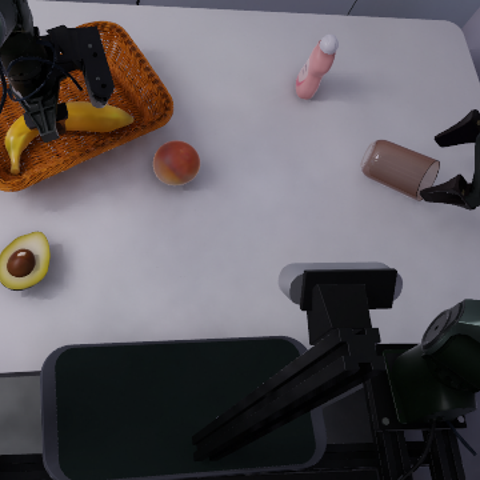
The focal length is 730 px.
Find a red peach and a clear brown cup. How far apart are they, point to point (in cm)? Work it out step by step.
Red peach: pixel (170, 166), depth ≈ 101.8 cm
Clear brown cup: pixel (382, 156), depth ≈ 107.9 cm
Difference in the image plane ≈ 31.7 cm
Depth difference = 107.9 - 101.8 = 6.1 cm
Distance = sqrt(difference in the image plane^2 + depth difference^2) = sqrt(31.7^2 + 6.1^2) = 32.3 cm
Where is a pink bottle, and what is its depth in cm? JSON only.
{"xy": [324, 55], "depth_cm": 109.5}
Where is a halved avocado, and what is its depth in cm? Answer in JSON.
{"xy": [12, 263], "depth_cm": 91.9}
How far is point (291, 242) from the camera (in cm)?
106.0
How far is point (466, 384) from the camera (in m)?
0.84
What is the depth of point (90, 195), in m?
1.03
